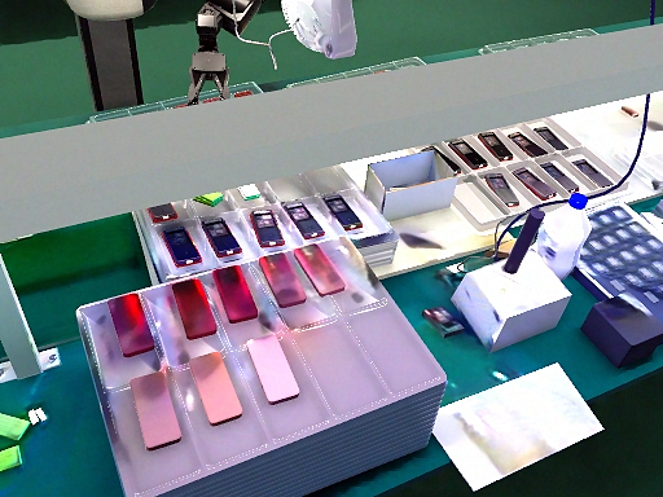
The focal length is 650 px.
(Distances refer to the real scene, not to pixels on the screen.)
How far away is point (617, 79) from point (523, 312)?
1.939 feet

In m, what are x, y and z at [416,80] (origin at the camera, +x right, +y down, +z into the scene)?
(0.085, -0.168, 0.654)

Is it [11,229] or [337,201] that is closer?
[11,229]

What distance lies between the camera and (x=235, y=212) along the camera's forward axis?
1379 millimetres

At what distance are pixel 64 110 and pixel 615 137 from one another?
2.448 m

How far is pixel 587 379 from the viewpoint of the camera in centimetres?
124.3

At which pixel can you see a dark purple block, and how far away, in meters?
(632, 326), 1.248 meters

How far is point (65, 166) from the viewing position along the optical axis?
20.08 inches

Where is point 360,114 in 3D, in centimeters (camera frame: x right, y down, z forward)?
(2.7, -12.3, 60.0)

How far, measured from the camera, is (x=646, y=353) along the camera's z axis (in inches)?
50.54

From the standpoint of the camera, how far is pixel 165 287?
3.560 ft

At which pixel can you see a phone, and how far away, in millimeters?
(150, 386), 936 millimeters

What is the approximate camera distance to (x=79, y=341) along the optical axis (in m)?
1.208

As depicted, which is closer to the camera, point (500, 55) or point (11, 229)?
point (11, 229)

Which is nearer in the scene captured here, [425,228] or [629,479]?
[425,228]

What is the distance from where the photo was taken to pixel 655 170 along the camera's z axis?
167.4 cm

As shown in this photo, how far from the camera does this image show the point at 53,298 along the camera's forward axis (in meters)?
1.276

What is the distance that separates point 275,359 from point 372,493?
276 mm

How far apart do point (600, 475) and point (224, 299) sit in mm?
1461
